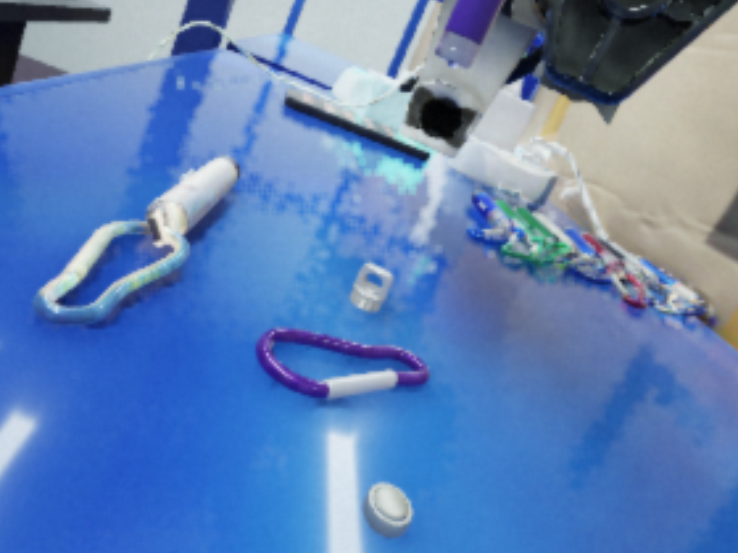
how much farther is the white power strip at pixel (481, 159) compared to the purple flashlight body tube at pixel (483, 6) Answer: about 0.324 m
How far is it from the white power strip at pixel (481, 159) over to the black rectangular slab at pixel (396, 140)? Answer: about 0.081 m
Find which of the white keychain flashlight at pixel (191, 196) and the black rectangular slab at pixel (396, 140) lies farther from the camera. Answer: the black rectangular slab
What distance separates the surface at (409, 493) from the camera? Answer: about 0.110 m
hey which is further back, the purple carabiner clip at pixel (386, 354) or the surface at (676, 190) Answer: the surface at (676, 190)
